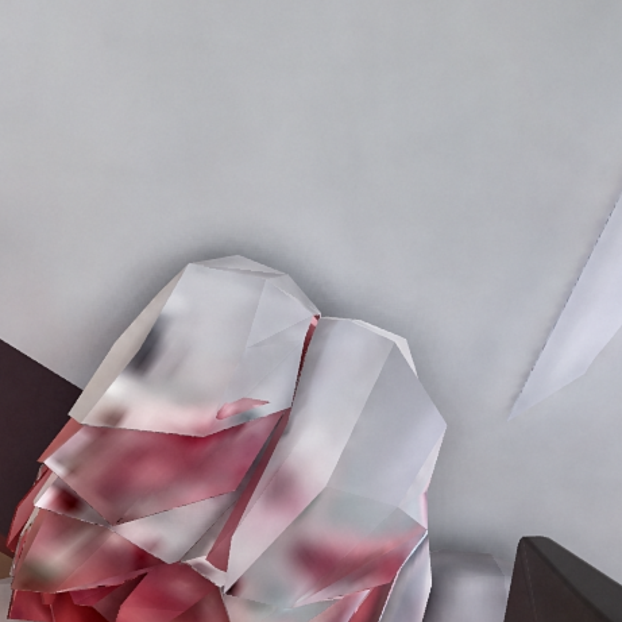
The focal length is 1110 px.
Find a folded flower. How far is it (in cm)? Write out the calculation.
Position in the image: (273, 475)
Endpoints: (41, 465), (427, 502)
Apparent size = sqrt((427 - 41)^2 + (502 - 465)^2) = 388 px
True size: about 4.1 cm
Depth = focal length * true size / apparent size = 1110 * 4.1 / 388 = 11.7 cm
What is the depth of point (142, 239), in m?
0.13
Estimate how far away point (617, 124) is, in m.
0.12
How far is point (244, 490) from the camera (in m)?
0.11
